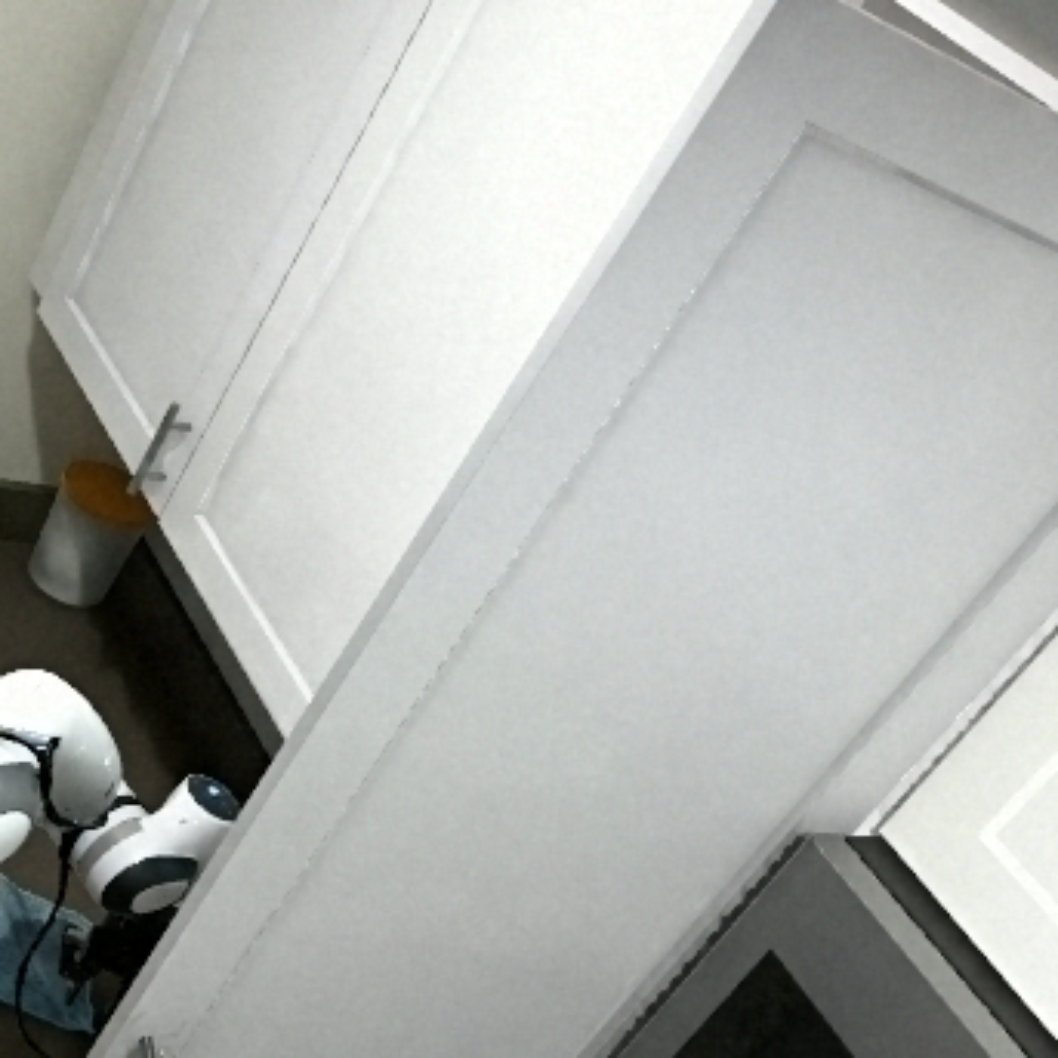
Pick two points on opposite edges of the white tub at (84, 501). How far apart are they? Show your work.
Actual size ≈ 22.4 cm
Edge pixels: (58, 598), (122, 469)
Size in pixels = √((122 − 58)² + (598 − 469)²) = 144 px
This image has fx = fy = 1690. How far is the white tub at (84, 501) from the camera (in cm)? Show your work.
Depth = focal length × actual size / size in pixels = 1690 × 22.4 / 144 = 262.9 cm
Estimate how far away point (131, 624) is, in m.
2.648
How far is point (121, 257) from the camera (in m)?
2.153
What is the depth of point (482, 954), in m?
1.245
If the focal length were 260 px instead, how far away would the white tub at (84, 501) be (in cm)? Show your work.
Depth = focal length × actual size / size in pixels = 260 × 22.4 / 144 = 40.4 cm
